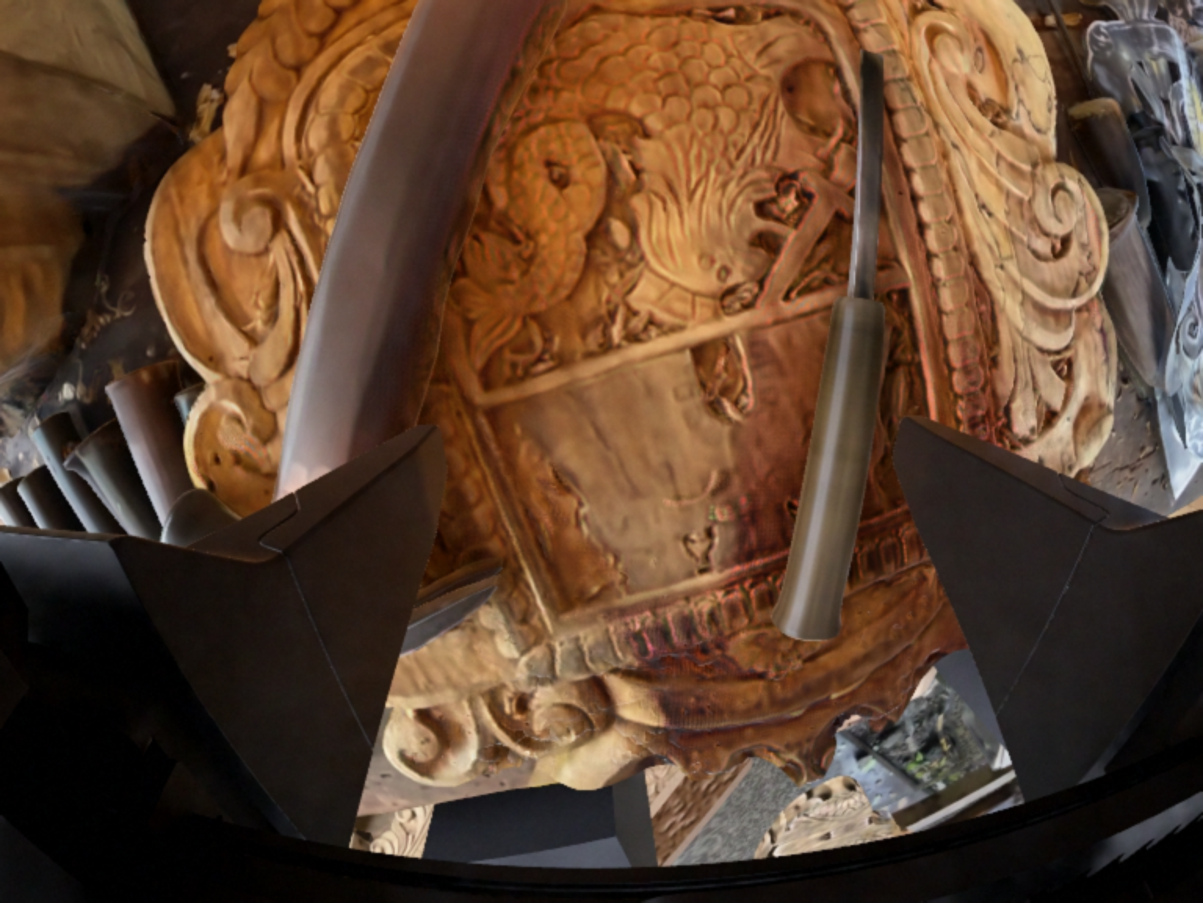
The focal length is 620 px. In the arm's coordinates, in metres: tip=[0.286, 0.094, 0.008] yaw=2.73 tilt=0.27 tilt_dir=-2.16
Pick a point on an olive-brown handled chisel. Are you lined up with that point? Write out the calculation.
Olive-brown handled chisel: at (830, 441)
Spot straight below the gripper: (635, 382)
Offset right in the picture ~ 0.061 m
Offset up in the picture ~ -0.018 m
Picture right, in the arm's axes = (cos(yaw), sin(yaw)) = (cos(2.73), sin(2.73)) = (-0.916, 0.400)
Picture up, in the arm's axes = (-sin(yaw), cos(yaw)) = (-0.400, -0.916)
Move = offset right * picture right + offset up * picture up = 0.061 * (-0.916, 0.400) + (-0.018) * (-0.400, -0.916) = (-0.049, 0.041) m
New position = tip + move = (0.286, 0.094) + (-0.049, 0.041) = (0.237, 0.135) m
Distance to move = sqrt((-0.049)**2 + 0.041**2) = 0.064 m
Lined up (within 0.02 m)? 0.064 >= 0.02, so no
